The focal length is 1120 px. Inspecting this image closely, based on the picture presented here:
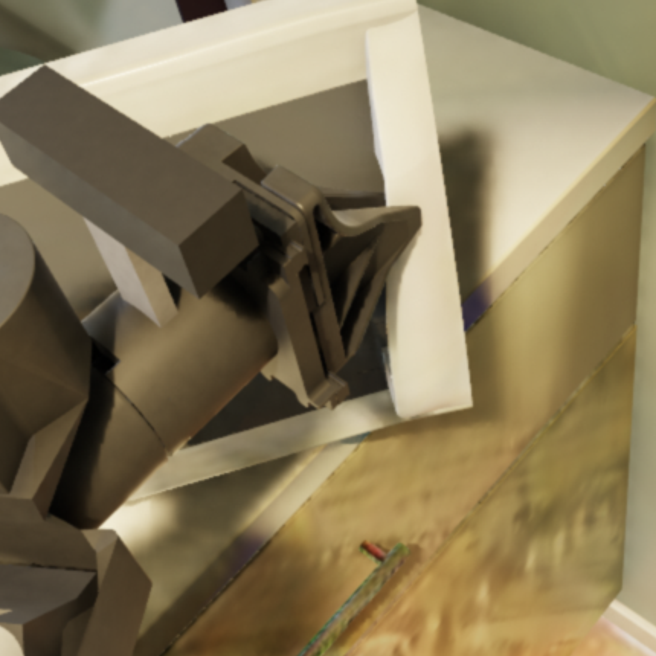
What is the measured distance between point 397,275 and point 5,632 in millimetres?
258

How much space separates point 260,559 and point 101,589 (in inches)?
13.84

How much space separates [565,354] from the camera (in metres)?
0.899

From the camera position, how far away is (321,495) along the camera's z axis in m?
0.700

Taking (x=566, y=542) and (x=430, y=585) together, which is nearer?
(x=430, y=585)

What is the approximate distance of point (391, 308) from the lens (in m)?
0.518

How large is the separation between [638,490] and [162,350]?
95.6 centimetres

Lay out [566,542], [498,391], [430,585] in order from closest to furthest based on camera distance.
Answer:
1. [498,391]
2. [430,585]
3. [566,542]

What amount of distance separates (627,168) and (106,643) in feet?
1.967

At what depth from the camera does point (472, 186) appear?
0.776m

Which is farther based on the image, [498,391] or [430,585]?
[430,585]

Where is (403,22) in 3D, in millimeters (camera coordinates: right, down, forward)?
(29, -117, 429)

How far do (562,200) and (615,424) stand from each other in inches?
15.37

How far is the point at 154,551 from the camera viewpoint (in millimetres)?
645

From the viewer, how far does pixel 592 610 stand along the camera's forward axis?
4.459 feet

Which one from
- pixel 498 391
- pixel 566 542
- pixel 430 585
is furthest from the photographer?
pixel 566 542

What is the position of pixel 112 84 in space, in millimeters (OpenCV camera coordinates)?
(-82, -93, 426)

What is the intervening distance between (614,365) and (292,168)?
1.967 ft

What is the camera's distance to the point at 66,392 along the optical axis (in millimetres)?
333

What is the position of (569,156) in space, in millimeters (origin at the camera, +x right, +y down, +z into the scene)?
(167, -118, 777)

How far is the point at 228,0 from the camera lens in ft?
2.225

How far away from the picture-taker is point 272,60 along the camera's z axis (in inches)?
17.03
